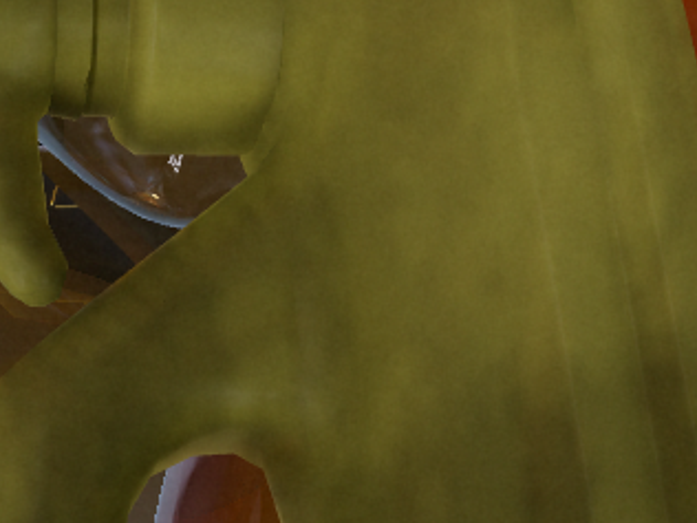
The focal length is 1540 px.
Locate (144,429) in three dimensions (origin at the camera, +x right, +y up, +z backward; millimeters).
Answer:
(-21, -17, -159)

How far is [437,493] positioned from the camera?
154 mm

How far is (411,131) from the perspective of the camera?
0.164 metres

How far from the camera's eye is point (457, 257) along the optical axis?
0.159 m

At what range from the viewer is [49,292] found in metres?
0.166

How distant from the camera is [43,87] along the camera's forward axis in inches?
6.89

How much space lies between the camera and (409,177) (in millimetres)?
163

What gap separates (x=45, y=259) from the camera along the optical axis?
0.543 feet

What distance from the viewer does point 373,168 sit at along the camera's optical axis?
166mm

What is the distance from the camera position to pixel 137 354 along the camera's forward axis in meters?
0.161
